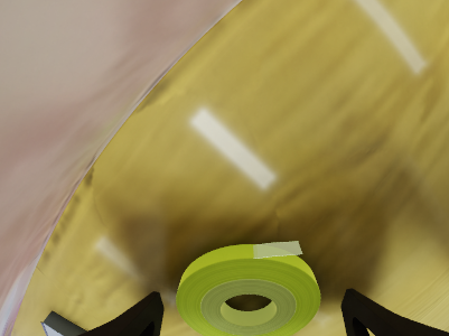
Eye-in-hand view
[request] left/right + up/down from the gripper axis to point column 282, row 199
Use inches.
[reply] right 0.4 inches and up 2.1 inches
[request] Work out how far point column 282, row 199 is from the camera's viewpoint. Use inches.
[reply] 3.7 inches
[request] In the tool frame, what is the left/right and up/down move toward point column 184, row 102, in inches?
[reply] left 1.0 inches and up 3.6 inches
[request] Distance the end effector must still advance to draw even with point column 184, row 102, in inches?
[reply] 0.4 inches
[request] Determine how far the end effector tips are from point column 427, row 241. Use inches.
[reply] 4.0 inches
